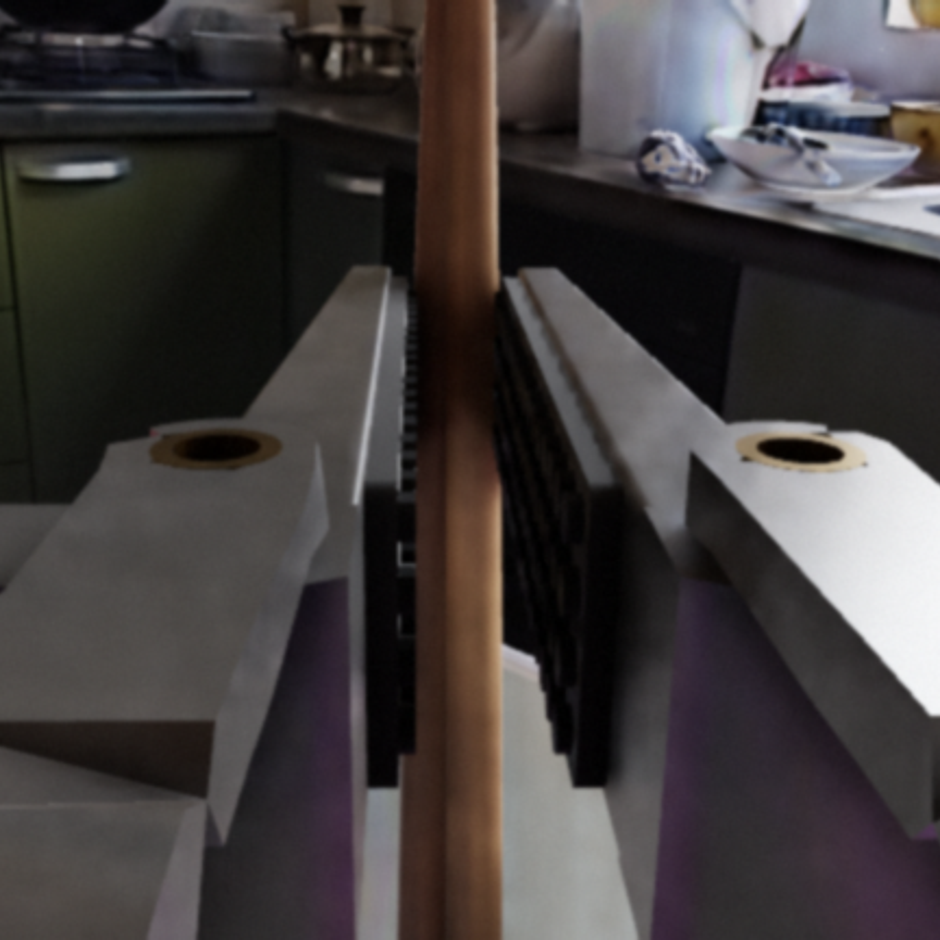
Prompt: In which direction and by how much should the end effector translate sideways to align with point (597, 877)?
(1) left by 21 mm
(2) right by 21 mm
Response: 2

Prompt: For alignment with point (534, 873), would you move the gripper left or right?
(1) right
(2) left
Response: 1

Prompt: Forward distance along the gripper's axis, fingertips to point (597, 877)? In mm, please.
Response: 7 mm

Prompt: How far away along the pointing direction is point (534, 873) from the gripper fingertips? In mm, please.
Response: 14 mm

Prompt: How far up or down in the gripper frame must the TCP shift to be aligned with point (597, 877)?
(1) up by 78 mm
(2) down by 78 mm
Response: 2

